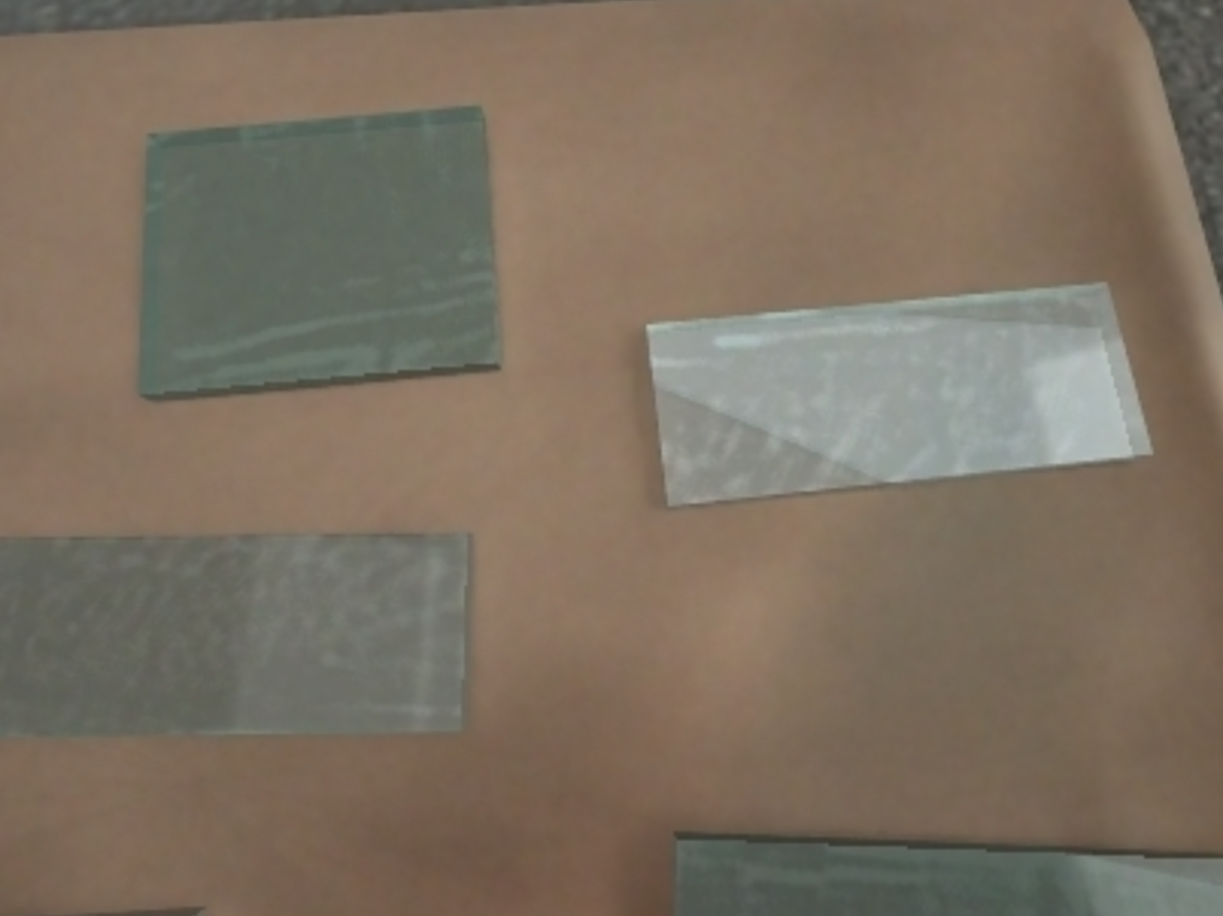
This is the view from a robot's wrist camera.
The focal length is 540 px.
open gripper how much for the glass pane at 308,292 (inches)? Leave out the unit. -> 2.1
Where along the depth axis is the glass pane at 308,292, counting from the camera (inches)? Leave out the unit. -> 3.3
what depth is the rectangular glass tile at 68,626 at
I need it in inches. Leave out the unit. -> 3.0
